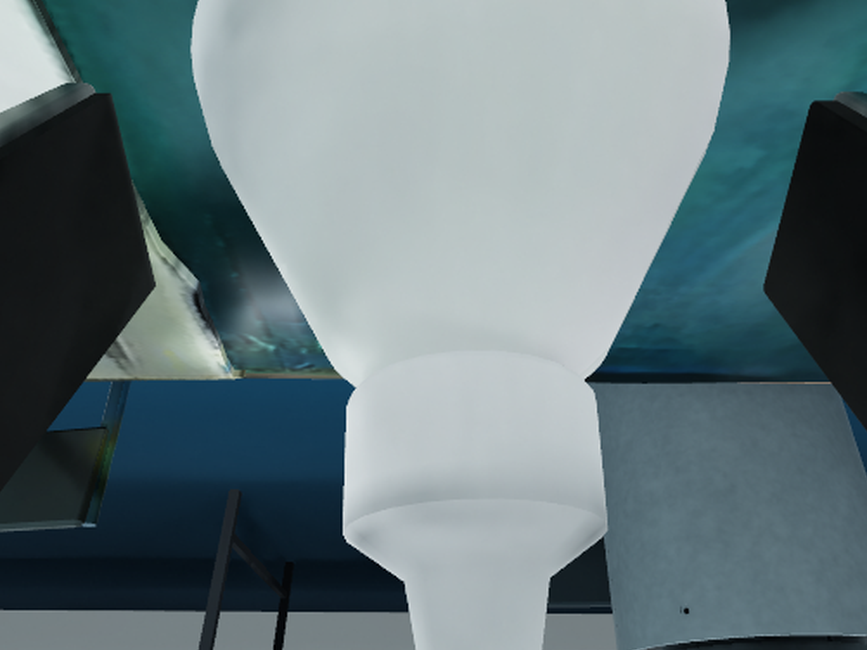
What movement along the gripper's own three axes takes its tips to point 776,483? 16.8 cm right; 24.3 cm down; 18.4 cm forward
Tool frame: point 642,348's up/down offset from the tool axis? 14.4 cm down
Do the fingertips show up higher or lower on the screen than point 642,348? higher
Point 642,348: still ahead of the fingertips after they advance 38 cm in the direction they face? no
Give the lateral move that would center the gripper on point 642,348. 8.1 cm right
